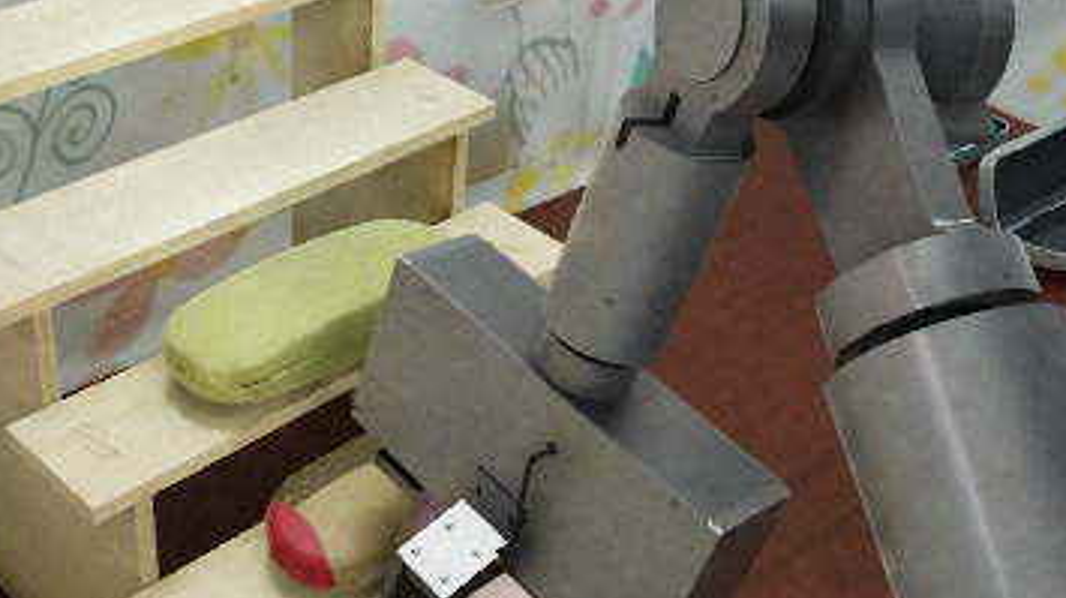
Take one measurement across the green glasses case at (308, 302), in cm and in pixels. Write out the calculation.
True size ≈ 6.3 cm
Endpoints: (283, 252), (341, 369)
Apparent size = √((341 - 283)² + (369 - 252)²) = 131 px
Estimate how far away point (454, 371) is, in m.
0.556
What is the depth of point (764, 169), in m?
1.194
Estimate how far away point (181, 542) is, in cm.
82.6
